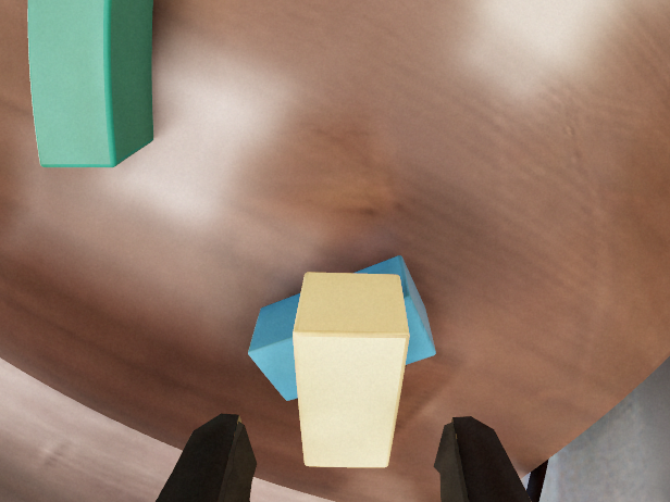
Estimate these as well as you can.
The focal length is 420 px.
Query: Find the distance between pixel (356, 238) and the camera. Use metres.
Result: Approximately 0.147 m.
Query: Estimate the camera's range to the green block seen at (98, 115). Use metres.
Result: Approximately 0.098 m.
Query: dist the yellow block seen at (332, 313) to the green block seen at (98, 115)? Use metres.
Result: Approximately 0.083 m.
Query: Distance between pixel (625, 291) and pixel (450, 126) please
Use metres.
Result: Approximately 0.112 m.
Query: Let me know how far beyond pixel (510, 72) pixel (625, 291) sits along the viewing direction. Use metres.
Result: Approximately 0.039 m.
